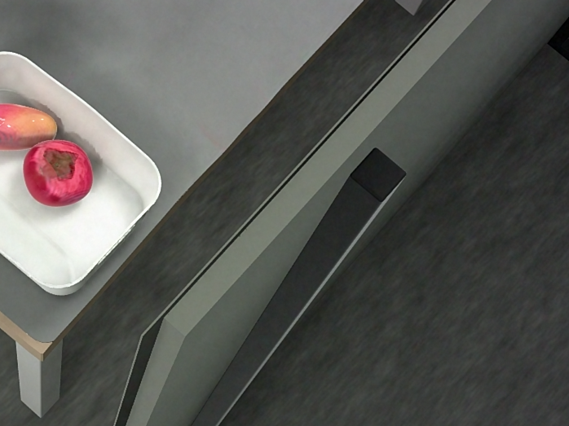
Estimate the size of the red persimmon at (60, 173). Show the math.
Physical size ~ 8.8 cm
Opposite edges: (22, 173), (92, 173)
Size in the image = 92 - 22 = 70 px
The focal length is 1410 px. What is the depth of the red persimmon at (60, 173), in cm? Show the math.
Depth = focal length * physical size / size in the image = 1410 * 8.8 / 70 = 177.3 cm
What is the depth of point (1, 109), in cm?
176.5
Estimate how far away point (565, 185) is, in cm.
270.5
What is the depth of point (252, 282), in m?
0.801
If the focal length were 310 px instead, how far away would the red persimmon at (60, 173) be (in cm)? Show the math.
Depth = focal length * physical size / size in the image = 310 * 8.8 / 70 = 39.0 cm
